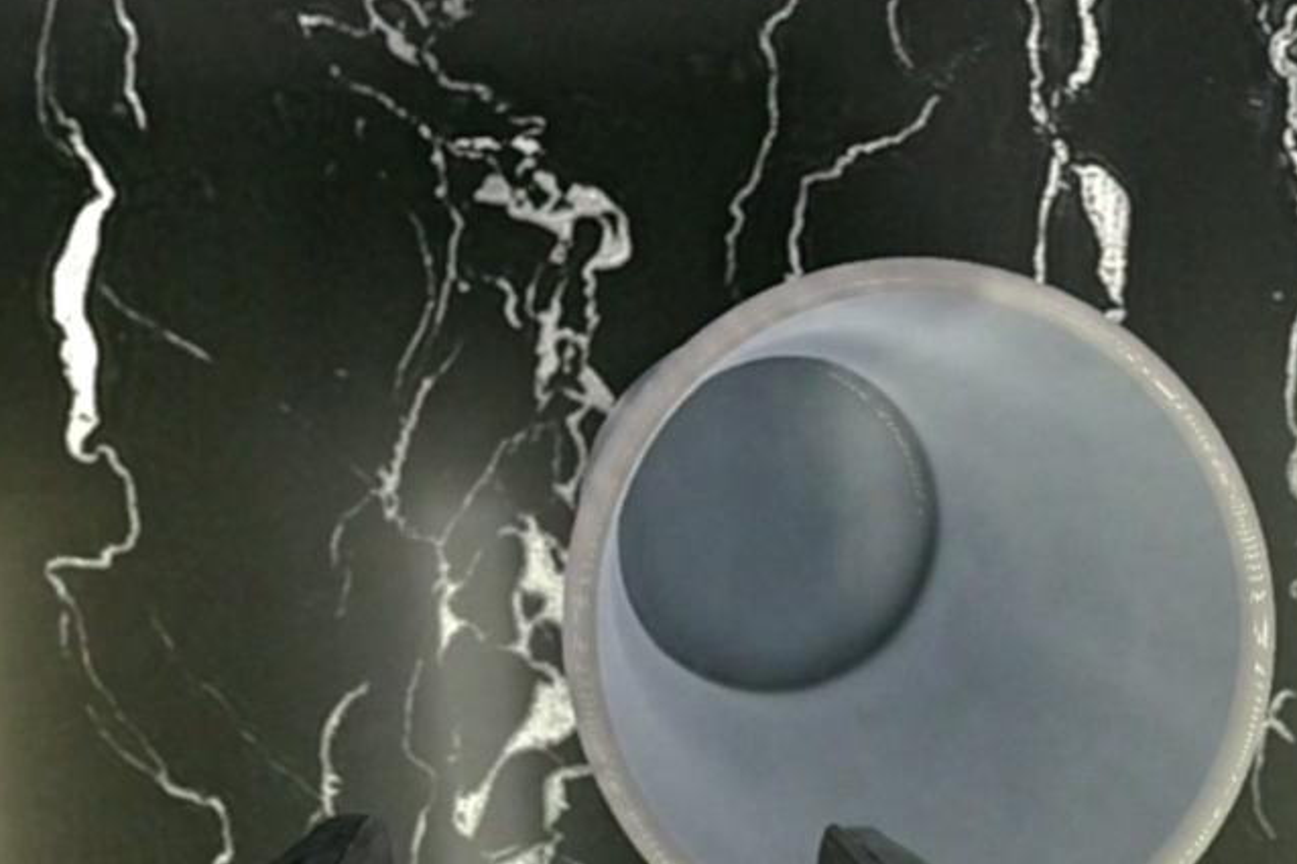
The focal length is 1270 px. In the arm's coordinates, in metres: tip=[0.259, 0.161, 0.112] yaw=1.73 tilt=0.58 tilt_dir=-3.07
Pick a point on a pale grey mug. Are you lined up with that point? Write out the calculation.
Pale grey mug: pixel (1011, 507)
Spot straight below the gripper: (578, 714)
Gap right in the picture ≈ 0.071 m
Gap up in the picture ≈ 0.016 m
Picture right, in the arm's axes = (cos(yaw), sin(yaw)) = (cos(1.73), sin(1.73)) = (-0.159, 0.987)
Picture up, in the arm's axes = (-sin(yaw), cos(yaw)) = (-0.987, -0.159)
Move = gap right * picture right + gap up * picture up = 0.071 * (-0.159, 0.987) + 0.016 * (-0.987, -0.159) = (-0.027, 0.068) m
Target = tip + move = (0.259, 0.161) + (-0.027, 0.068) = (0.232, 0.229) m
Length of the move = sqrt((-0.027)^2 + 0.068^2) = 0.073 m
Lined up (within 0.02 m)? 0.073 >= 0.02, so no
